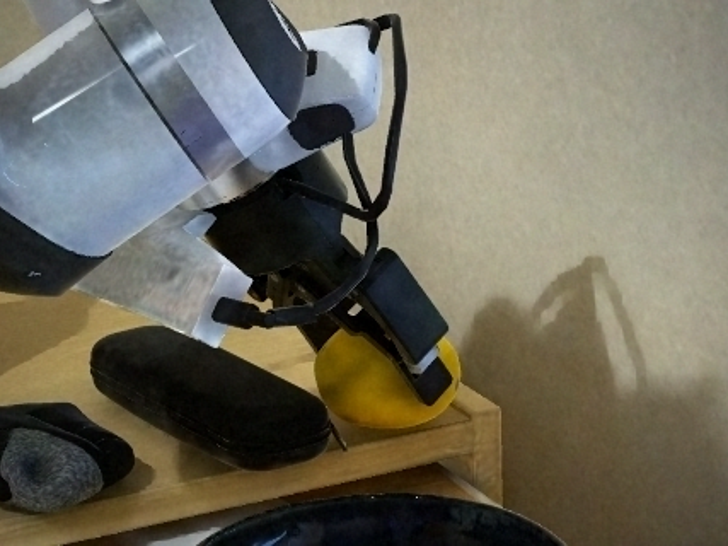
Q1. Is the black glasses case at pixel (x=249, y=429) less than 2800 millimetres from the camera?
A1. yes

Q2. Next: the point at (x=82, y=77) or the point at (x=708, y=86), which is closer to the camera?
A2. the point at (x=82, y=77)

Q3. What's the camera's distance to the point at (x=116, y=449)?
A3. about 1174 millimetres

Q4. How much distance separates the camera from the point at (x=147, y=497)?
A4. about 1189 millimetres

